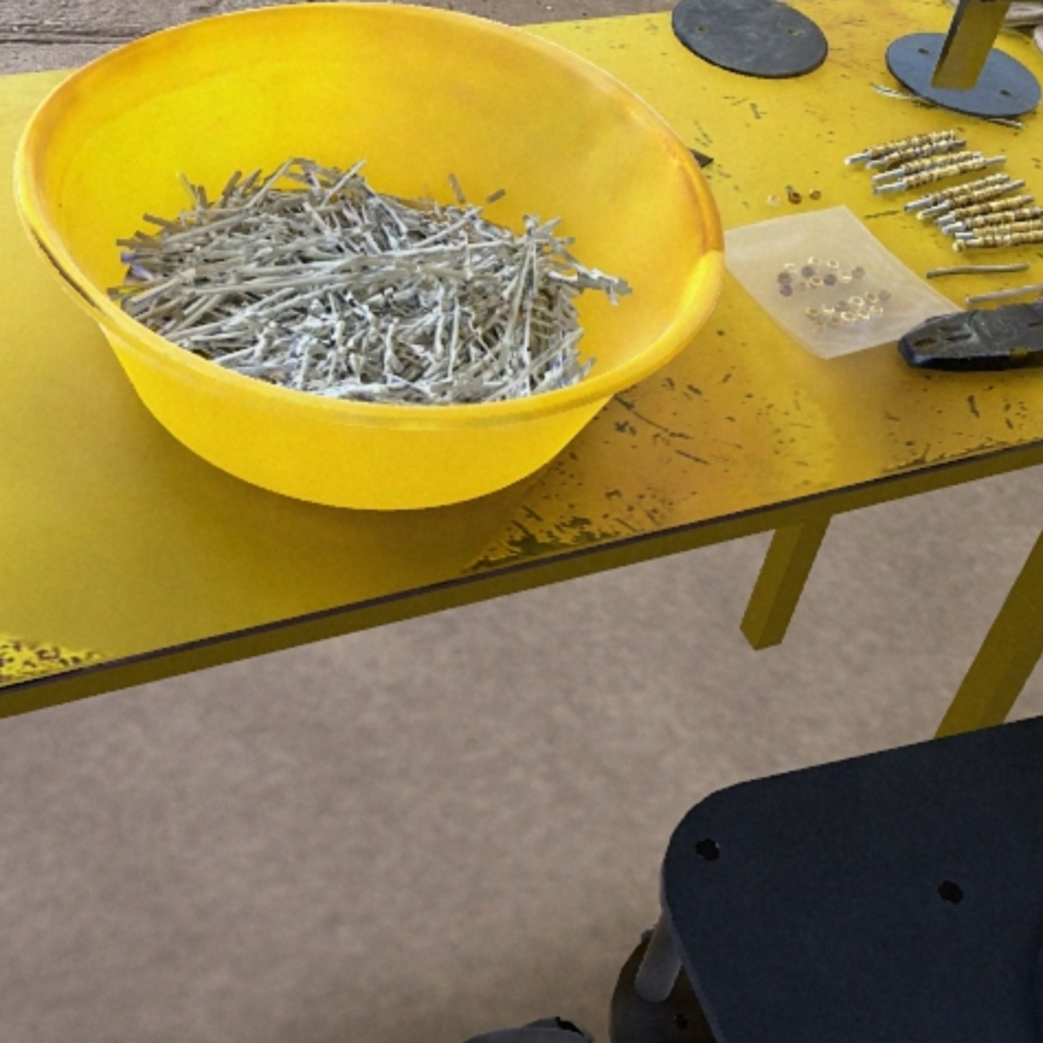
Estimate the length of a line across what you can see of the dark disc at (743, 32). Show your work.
True size ≈ 8.7 cm
Edge pixels: (672, 15), (827, 54)
Size in pixels = √((827 - 672)² + (54 - 15)²) = 160 px
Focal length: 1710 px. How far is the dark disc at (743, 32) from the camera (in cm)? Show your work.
Distance from the camera = focal length · true size / size in pixels = 1710 · 8.7 / 160 = 93.0 cm
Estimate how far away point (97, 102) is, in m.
0.671
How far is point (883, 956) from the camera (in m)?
0.821
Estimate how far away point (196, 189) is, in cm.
72.4
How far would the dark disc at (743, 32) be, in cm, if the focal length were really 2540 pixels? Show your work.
Distance from the camera = focal length · true size / size in pixels = 2540 · 8.7 / 160 = 138.1 cm
